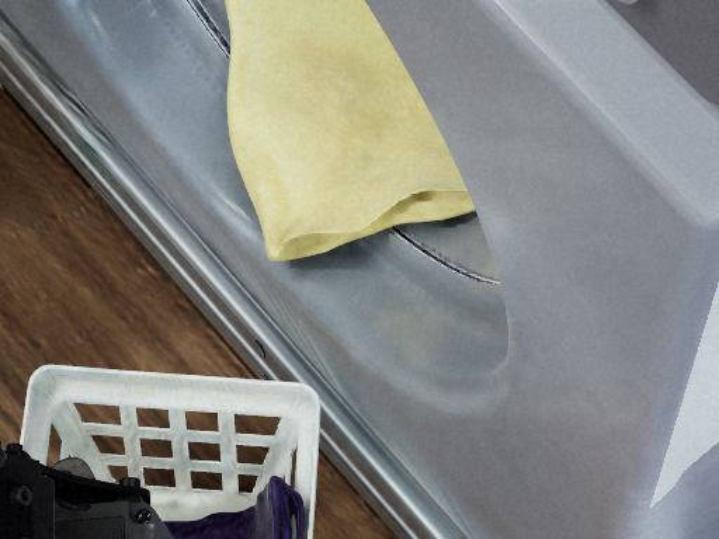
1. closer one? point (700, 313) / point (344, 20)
point (700, 313)
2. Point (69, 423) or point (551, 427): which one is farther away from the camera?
point (69, 423)
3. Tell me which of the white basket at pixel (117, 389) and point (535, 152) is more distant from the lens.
white basket at pixel (117, 389)
